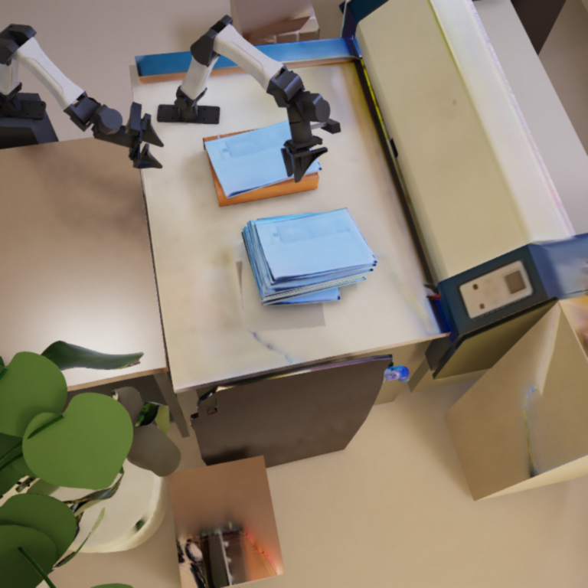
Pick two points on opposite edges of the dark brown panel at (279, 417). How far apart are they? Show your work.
True span ≈ 52.7 cm
Edges: (196, 436), (376, 397)
Apparent span = √((376 − 196)² + (436 − 397)²) = 184 px
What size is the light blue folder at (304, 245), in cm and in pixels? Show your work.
True span ≈ 29.2 cm
Edges: (263, 254), (362, 235)
Apparent span = √((362 − 263)² + (254 − 235)²) = 101 px
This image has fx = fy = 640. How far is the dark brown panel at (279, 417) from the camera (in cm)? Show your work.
Distance = focal length × true span / apparent span = 640 × 52.7 / 184 = 183.3 cm
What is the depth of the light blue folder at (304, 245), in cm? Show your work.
Distance = focal length × true span / apparent span = 640 × 29.2 / 101 = 185.0 cm
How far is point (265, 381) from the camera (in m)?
1.516
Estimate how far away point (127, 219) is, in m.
1.893
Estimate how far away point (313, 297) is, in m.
1.794
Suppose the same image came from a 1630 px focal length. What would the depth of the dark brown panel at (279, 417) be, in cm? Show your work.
Distance = focal length × true span / apparent span = 1630 × 52.7 / 184 = 466.9 cm
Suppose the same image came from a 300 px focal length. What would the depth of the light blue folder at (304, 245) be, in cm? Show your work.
Distance = focal length × true span / apparent span = 300 × 29.2 / 101 = 86.7 cm
